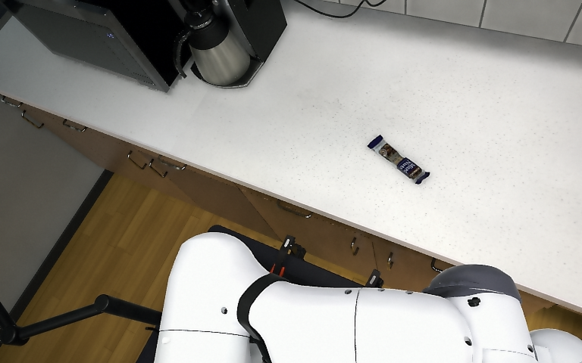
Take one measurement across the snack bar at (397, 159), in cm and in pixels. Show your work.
True size ≈ 15.7 cm
Opposite edges: (372, 140), (424, 179)
Apparent size = √((424 - 372)² + (179 - 140)²) = 65 px
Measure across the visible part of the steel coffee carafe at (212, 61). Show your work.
True size ≈ 19.5 cm
Opposite edges: (184, 28), (231, 83)
Apparent size = √((231 - 184)² + (83 - 28)²) = 72 px
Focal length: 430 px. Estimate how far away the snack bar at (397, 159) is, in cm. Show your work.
Distance = focal length × true size / apparent size = 430 × 15.7 / 65 = 103.9 cm
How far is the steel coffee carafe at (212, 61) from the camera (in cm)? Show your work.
Distance = focal length × true size / apparent size = 430 × 19.5 / 72 = 116.5 cm
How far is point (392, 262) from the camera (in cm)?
128.6
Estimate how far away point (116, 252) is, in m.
2.10
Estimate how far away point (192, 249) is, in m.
0.53
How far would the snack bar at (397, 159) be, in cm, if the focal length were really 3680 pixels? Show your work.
Distance = focal length × true size / apparent size = 3680 × 15.7 / 65 = 888.9 cm
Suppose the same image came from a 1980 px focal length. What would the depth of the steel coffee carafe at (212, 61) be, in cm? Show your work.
Distance = focal length × true size / apparent size = 1980 × 19.5 / 72 = 536.2 cm
